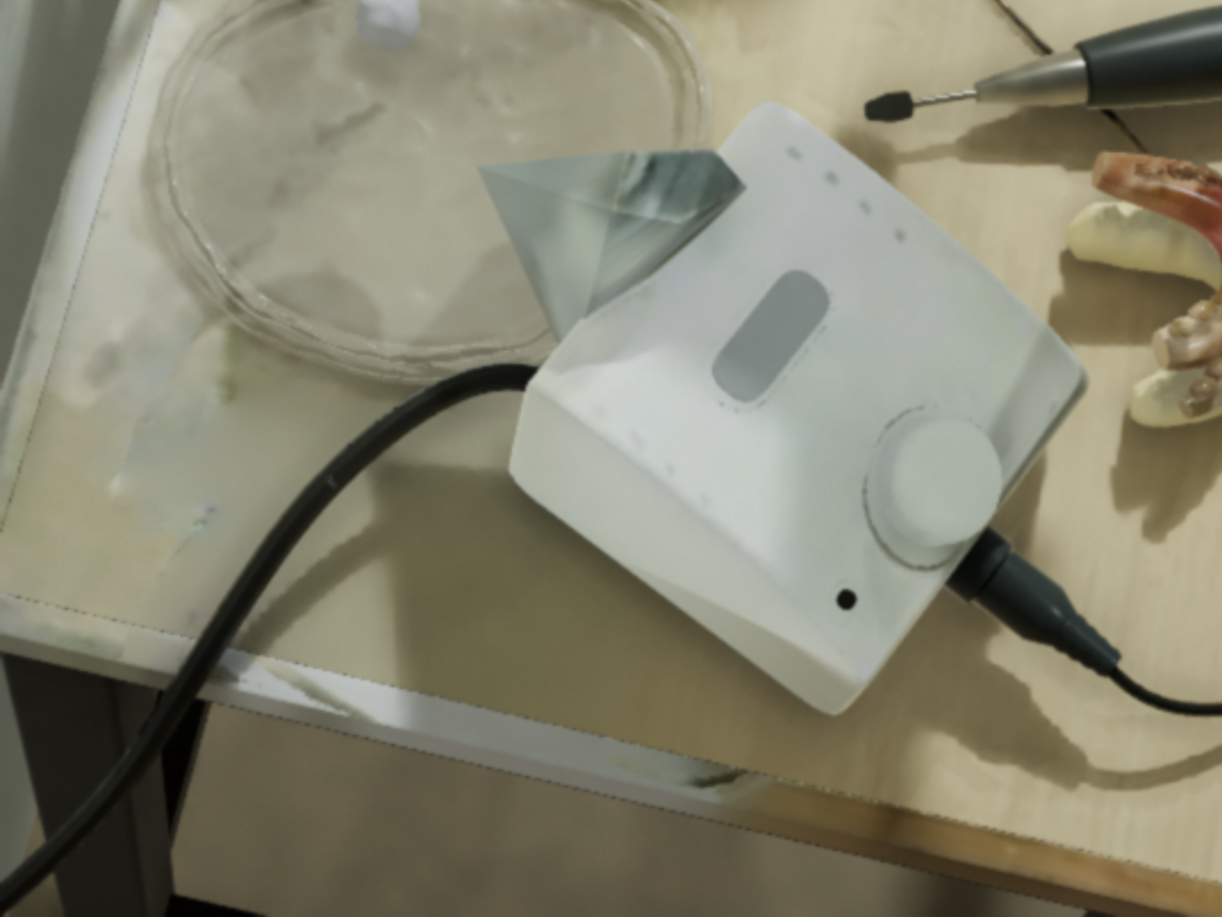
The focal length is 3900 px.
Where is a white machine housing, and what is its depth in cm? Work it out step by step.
Location: (761, 360)
Edge pixels: (762, 101), (833, 713)
Size in the image = √((833 - 762)² + (713 - 101)²) = 616 px
Actual size ≈ 15.8 cm
Depth = focal length × actual size / size in the image = 3900 × 15.8 / 616 = 100.0 cm
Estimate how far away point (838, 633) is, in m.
0.970
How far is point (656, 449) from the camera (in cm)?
96.1
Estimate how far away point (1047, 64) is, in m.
1.079
